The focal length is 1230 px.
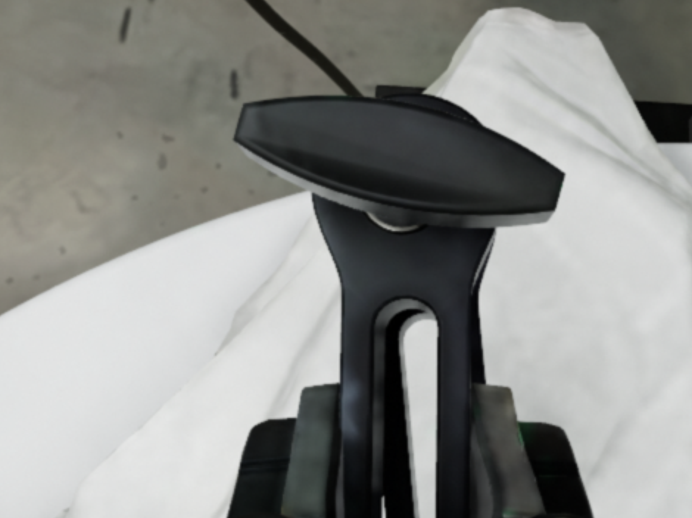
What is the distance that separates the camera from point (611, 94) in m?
0.383

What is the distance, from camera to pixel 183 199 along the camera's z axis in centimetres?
112.9

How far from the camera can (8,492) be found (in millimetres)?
406

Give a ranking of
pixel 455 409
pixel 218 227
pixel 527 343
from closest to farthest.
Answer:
pixel 455 409, pixel 527 343, pixel 218 227

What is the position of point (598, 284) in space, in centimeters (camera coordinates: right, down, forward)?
(7.4, 0.8, 35.7)

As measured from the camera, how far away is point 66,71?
1.150m

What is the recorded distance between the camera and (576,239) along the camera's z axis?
36.1 centimetres

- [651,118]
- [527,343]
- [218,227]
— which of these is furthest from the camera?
[651,118]

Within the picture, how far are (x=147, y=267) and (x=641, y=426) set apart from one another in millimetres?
168

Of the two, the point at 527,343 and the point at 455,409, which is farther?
the point at 527,343

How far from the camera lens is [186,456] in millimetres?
357

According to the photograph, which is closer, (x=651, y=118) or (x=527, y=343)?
(x=527, y=343)

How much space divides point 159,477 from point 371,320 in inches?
8.47

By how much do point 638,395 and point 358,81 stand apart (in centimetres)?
79.5

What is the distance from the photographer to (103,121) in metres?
1.142

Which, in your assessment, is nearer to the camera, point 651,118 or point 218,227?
point 218,227

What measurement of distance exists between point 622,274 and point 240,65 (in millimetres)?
821

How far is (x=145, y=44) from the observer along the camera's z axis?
3.760 ft

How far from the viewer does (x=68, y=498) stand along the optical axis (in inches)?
15.90

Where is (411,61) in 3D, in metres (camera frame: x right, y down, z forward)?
(0.060, -0.181, 1.123)

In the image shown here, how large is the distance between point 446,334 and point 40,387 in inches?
10.97

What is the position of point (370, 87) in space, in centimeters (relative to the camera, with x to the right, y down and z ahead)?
(2.2, -15.7, 112.4)

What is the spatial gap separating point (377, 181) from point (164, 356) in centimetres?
27.9
